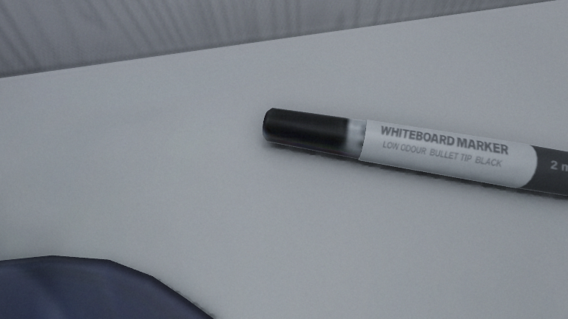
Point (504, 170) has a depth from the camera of 10.2 cm.
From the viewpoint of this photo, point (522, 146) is 10.3 cm away.
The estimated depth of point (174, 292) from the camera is 9.0 cm.
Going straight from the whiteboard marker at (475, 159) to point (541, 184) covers 2.6 cm.
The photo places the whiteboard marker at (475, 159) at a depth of 10.3 cm.
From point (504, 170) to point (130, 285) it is 14.4 cm.
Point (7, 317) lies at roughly 8.8 cm from the camera.
